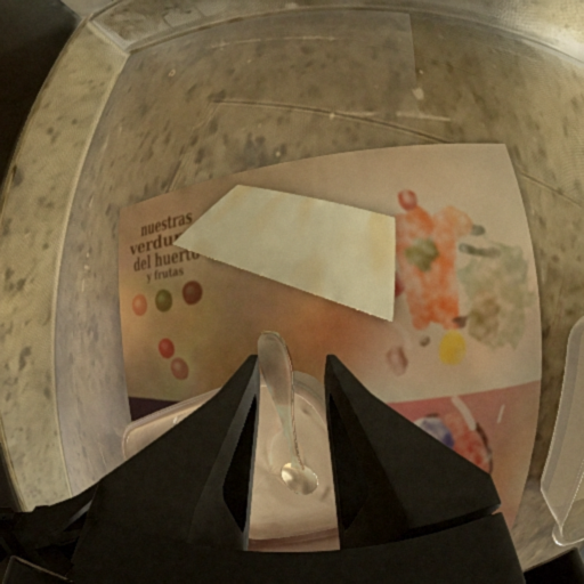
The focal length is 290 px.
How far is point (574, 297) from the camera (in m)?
0.126
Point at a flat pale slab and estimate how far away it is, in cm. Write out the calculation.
Location: (309, 245)
Endpoints: (282, 282), (312, 197)
Apparent span = √((312 − 282)² + (282 − 197)²) = 90 px
Physical span ≈ 5.3 cm
Distance = focal length × physical span / apparent span = 290 × 5.3 / 90 = 17.1 cm
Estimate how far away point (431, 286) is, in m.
0.150
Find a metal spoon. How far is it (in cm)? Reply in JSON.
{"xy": [275, 348], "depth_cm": 10.2}
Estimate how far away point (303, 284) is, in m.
0.165
